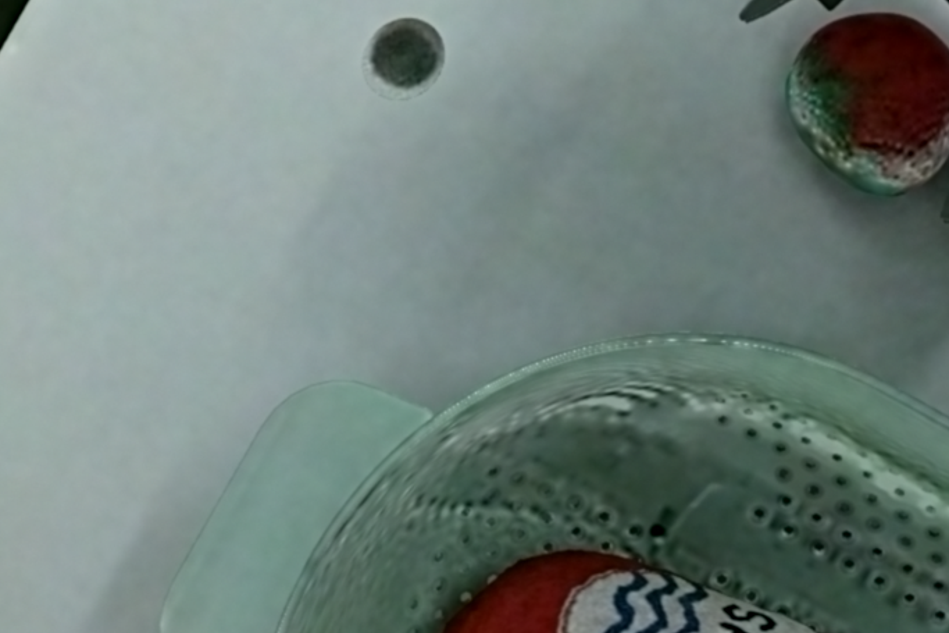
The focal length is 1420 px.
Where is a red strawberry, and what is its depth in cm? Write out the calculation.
Pixel: (855, 121)
Endpoints: (813, 33), (943, 163)
Size in the image = √((943 − 813)² + (163 − 33)²) = 184 px
Actual size ≈ 4.8 cm
Distance from the camera = focal length × actual size ÷ size in the image = 1420 × 4.8 ÷ 184 = 37.0 cm
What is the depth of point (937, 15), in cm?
40.2
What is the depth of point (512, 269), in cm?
39.6
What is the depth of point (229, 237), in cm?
39.9
